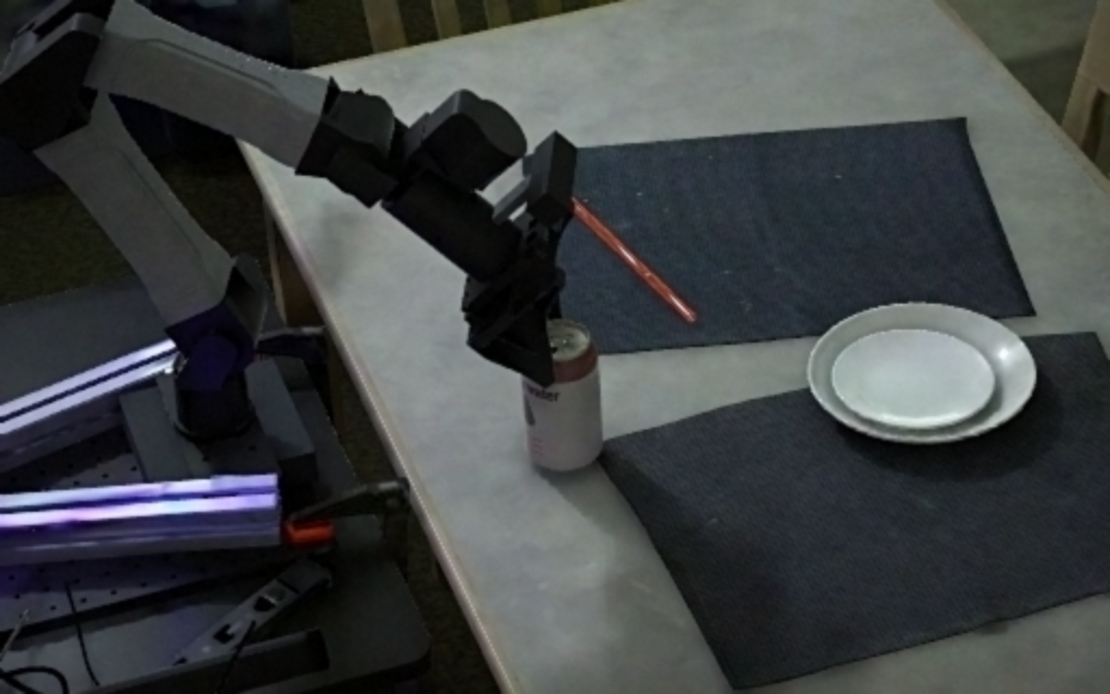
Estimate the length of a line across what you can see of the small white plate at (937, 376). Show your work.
True size ≈ 13.9 cm
Opposite edges: (832, 379), (995, 379)
Apparent size = 995 - 832 = 163 px
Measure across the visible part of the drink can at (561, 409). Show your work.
True size ≈ 12.8 cm
Opposite edges: (557, 319), (565, 470)
Apparent size = √((565 - 557)² + (470 - 319)²) = 151 px
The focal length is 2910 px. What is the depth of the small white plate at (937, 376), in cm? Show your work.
Depth = focal length · true size / apparent size = 2910 · 13.9 / 163 = 248.2 cm
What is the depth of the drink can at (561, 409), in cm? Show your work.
Depth = focal length · true size / apparent size = 2910 · 12.8 / 151 = 246.7 cm
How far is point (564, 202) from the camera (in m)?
2.284
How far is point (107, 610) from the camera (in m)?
2.375
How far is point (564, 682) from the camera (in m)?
2.264
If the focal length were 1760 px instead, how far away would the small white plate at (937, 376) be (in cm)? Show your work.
Depth = focal length · true size / apparent size = 1760 · 13.9 / 163 = 150.1 cm
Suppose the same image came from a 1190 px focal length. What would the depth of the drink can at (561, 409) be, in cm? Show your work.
Depth = focal length · true size / apparent size = 1190 · 12.8 / 151 = 100.9 cm
